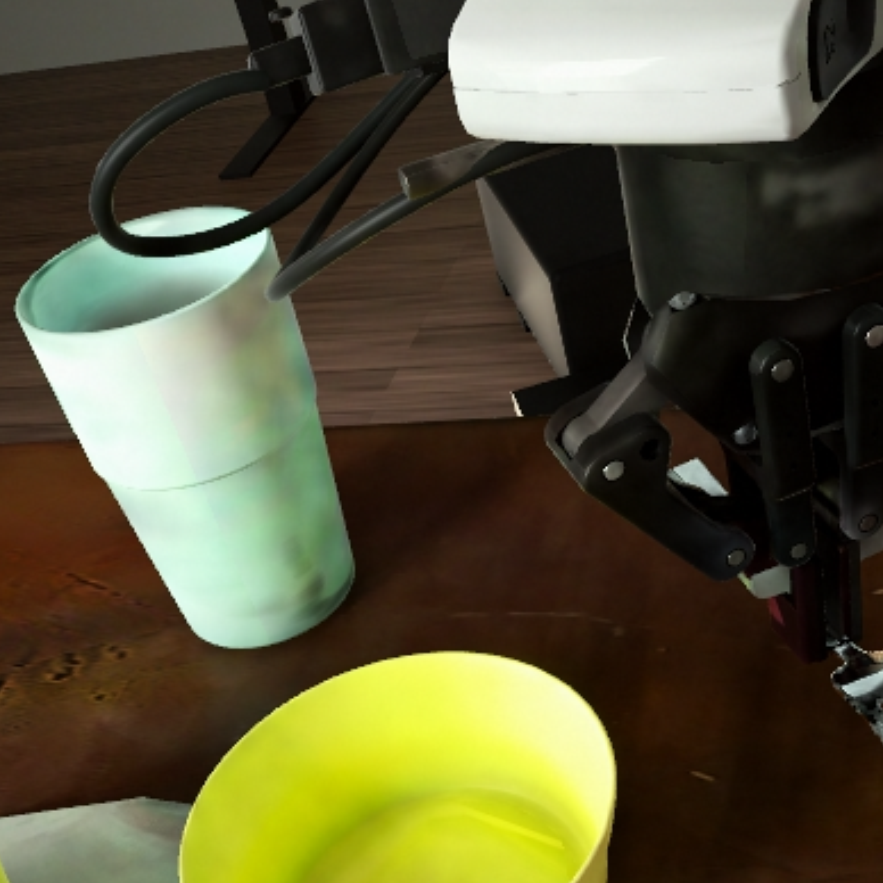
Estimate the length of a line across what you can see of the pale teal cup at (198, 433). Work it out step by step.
Actual size: about 7.8 cm
Opposite edges: (105, 480), (314, 376)
Apparent size = sqrt((314 - 105)^2 + (480 - 376)^2) = 233 px
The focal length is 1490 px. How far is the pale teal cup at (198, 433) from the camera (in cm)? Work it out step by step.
Distance from the camera = focal length * actual size / apparent size = 1490 * 7.8 / 233 = 49.9 cm
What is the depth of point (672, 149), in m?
0.31
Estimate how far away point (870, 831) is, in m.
0.42
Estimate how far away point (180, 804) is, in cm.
48.2
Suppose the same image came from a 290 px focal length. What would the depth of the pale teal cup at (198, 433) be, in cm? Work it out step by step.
Distance from the camera = focal length * actual size / apparent size = 290 * 7.8 / 233 = 9.7 cm
